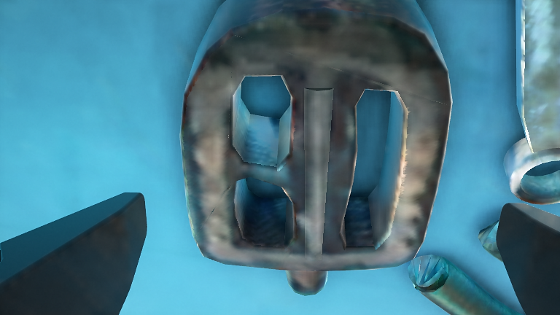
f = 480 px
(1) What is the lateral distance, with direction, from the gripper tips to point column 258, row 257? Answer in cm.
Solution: Left by 1.6 cm.
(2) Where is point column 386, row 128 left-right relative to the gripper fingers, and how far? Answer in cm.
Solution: Right by 1.9 cm.
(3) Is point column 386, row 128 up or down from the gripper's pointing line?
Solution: Up.
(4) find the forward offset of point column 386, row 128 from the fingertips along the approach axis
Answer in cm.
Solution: Around 3.0 cm.
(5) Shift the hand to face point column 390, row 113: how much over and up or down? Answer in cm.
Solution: Right by 1.9 cm, then up by 1.8 cm.
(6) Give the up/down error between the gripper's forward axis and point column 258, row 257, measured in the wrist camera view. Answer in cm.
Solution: Down by 2.6 cm.
